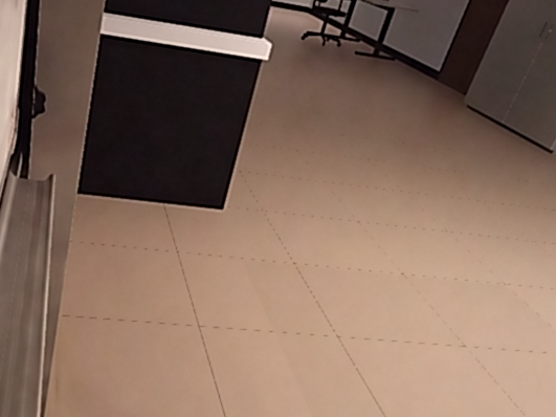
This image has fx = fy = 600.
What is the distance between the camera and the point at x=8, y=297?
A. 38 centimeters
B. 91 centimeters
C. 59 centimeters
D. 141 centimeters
C.
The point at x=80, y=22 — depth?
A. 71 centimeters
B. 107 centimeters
B.
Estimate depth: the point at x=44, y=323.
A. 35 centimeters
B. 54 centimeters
B.
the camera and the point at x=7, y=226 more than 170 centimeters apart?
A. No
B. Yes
A.
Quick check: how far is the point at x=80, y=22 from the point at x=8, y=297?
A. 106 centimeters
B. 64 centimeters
B.
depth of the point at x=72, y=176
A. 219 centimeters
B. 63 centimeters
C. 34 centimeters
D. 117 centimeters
D.
